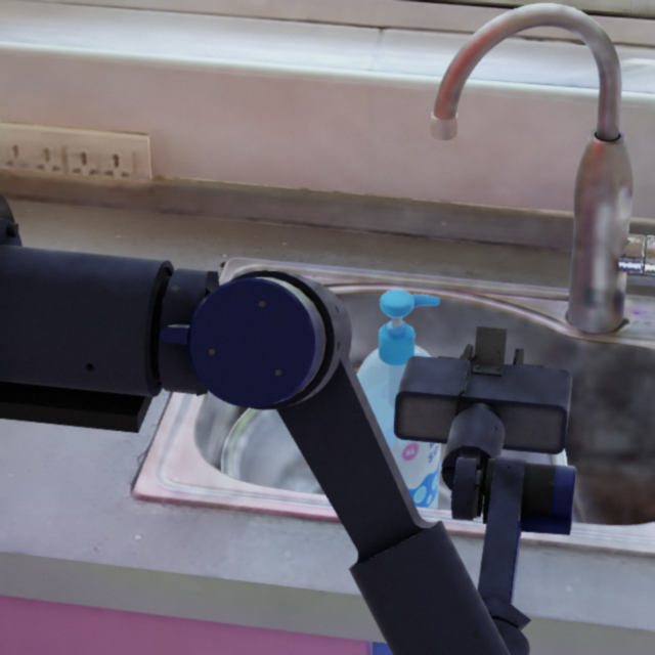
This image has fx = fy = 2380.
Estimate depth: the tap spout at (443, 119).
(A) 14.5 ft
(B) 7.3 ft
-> B
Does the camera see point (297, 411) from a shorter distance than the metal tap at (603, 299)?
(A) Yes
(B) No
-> A
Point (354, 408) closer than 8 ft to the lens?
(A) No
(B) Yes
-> B
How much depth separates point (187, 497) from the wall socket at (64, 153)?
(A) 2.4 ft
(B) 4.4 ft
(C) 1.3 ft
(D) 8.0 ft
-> C
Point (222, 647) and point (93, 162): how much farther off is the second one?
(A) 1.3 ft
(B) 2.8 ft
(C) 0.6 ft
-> A
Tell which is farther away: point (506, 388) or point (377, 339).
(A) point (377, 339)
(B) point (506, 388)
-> A
